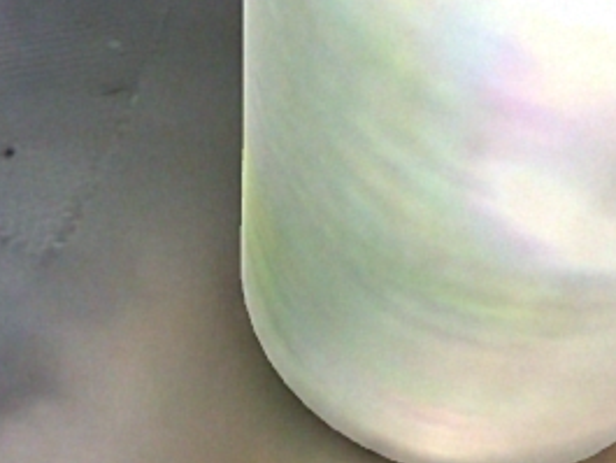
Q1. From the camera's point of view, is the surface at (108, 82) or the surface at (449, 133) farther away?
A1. the surface at (108, 82)

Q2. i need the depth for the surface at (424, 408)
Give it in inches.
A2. about 4.3in

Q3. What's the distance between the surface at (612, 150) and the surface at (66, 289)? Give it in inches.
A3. about 4.7in

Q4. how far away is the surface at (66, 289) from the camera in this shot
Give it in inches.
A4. about 5.8in

